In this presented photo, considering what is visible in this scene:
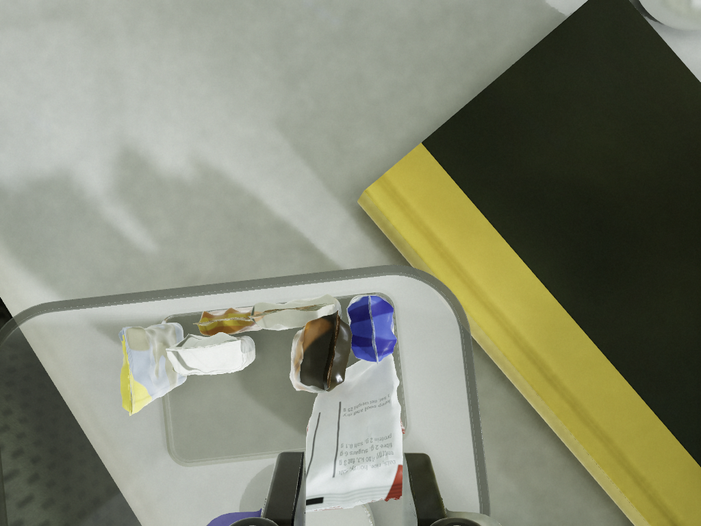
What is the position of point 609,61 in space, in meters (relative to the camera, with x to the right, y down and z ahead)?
(0.126, -0.098, 0.321)

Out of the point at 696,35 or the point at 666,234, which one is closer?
the point at 666,234

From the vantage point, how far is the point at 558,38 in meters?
0.322

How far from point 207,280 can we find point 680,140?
253 mm

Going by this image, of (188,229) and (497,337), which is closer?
(497,337)

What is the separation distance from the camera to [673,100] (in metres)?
0.321

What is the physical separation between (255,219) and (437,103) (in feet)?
0.395

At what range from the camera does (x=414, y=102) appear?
36.9cm

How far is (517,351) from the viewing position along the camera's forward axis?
31.9cm

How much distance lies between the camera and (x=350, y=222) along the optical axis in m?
0.368

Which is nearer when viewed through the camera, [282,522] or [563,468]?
[282,522]

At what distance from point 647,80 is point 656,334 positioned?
0.123 metres

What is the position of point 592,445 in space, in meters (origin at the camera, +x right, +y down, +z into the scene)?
(0.116, 0.088, 0.318)

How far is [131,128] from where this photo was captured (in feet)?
1.214

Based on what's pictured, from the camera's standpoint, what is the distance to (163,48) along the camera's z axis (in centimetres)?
37.1

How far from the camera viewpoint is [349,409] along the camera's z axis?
1.024 feet

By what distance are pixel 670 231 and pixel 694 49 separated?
12.1 centimetres
